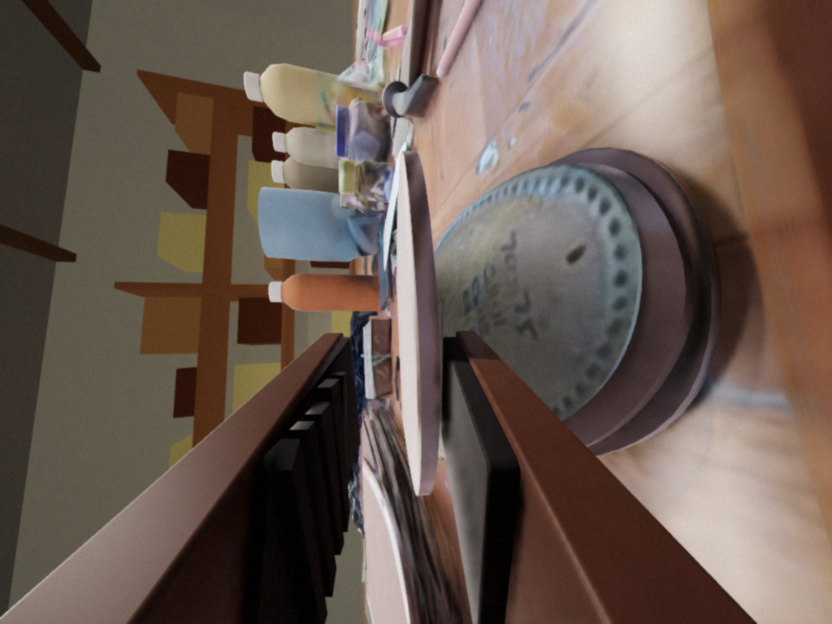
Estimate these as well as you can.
The left/right gap between the gripper fingers and the hammer at (397,99) measures 10 millimetres to the left.
In the gripper's forward direction, the gap from the tips to the hammer at (397,99) measures 301 millimetres.
To bring the jaws onto the hammer at (397,99) vertically in the wrist view, the gripper should travel 184 millimetres up.
